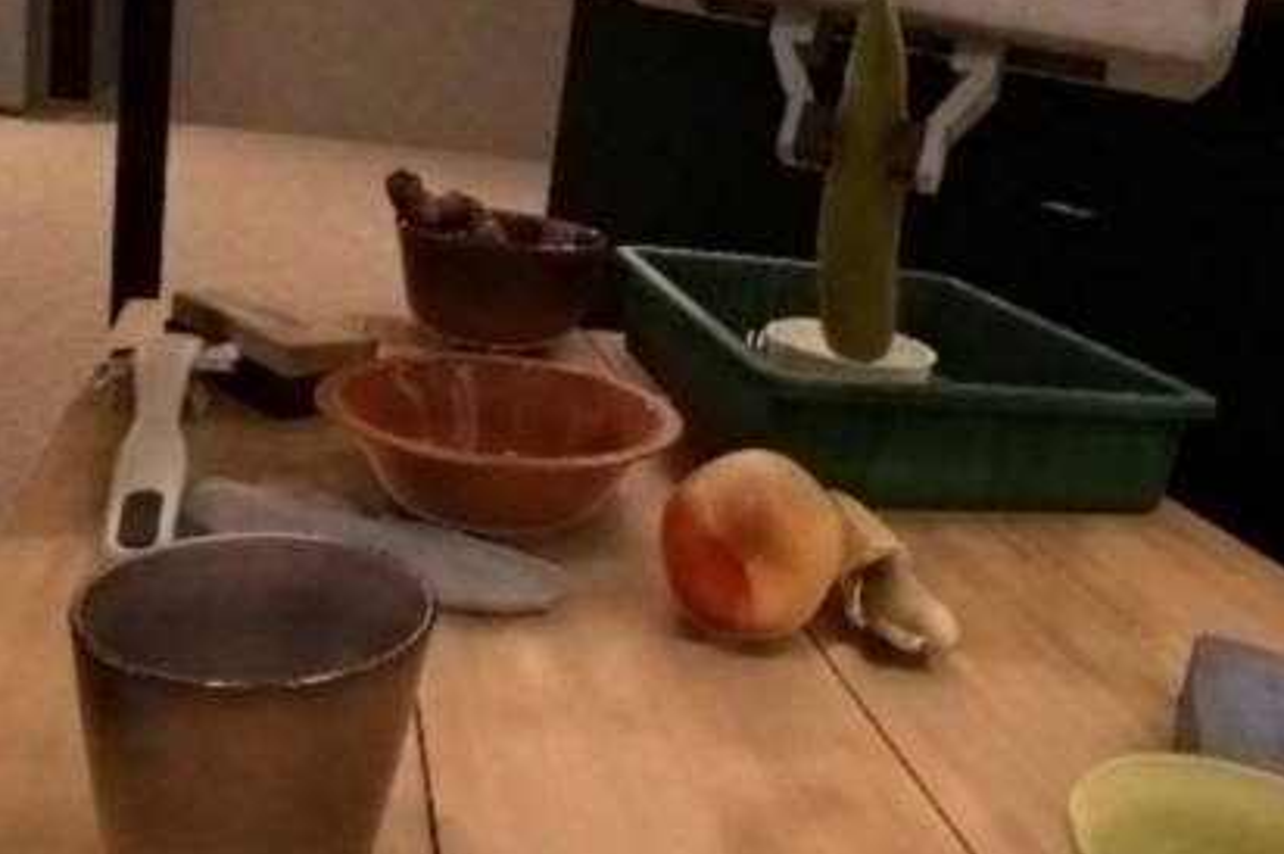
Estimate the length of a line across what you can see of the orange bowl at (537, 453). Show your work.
Physical span ≈ 13.1 cm
Opposite edges: (361, 442), (676, 442)
Apparent span = 676 - 361 = 315 px
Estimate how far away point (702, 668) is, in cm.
45.5
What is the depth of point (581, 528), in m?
0.566
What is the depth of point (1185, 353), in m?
1.013
